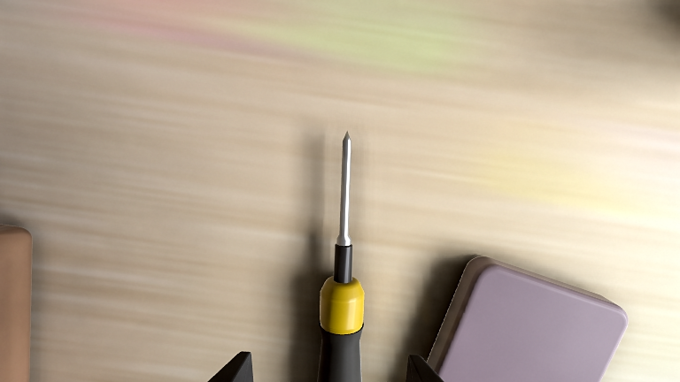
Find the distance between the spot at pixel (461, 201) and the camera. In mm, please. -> Around 174 mm
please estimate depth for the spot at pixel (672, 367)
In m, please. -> Around 0.186 m
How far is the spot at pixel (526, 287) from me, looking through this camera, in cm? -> Around 16.3 cm
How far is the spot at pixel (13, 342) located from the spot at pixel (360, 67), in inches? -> Around 8.4 in
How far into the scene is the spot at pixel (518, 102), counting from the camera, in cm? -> Around 16.8 cm
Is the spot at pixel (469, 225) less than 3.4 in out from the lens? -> No
